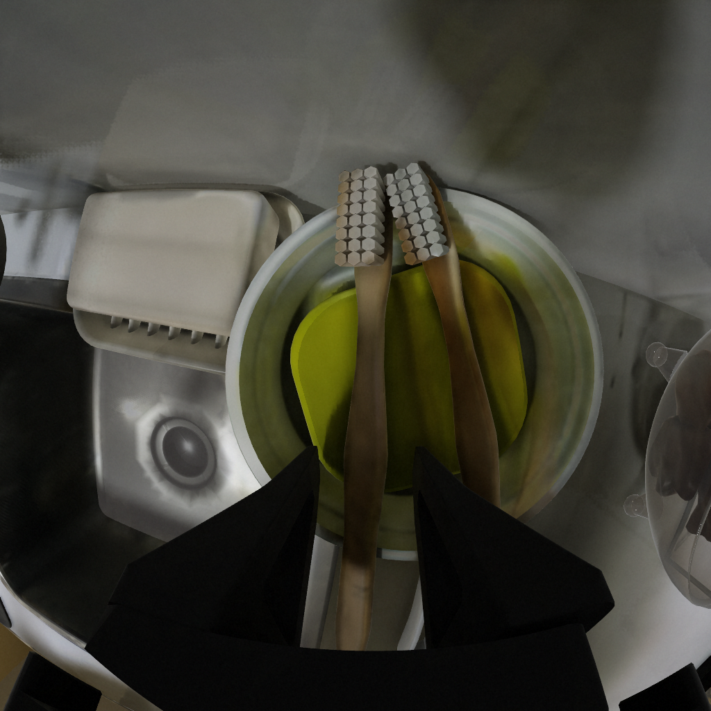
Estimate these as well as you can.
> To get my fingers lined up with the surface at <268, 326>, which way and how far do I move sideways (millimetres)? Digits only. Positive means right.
-35
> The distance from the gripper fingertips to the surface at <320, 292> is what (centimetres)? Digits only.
6.7
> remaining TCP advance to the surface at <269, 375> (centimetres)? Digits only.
2.4
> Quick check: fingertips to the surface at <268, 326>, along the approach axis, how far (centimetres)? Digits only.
2.4
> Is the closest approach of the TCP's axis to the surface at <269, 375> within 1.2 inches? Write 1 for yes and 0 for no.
0
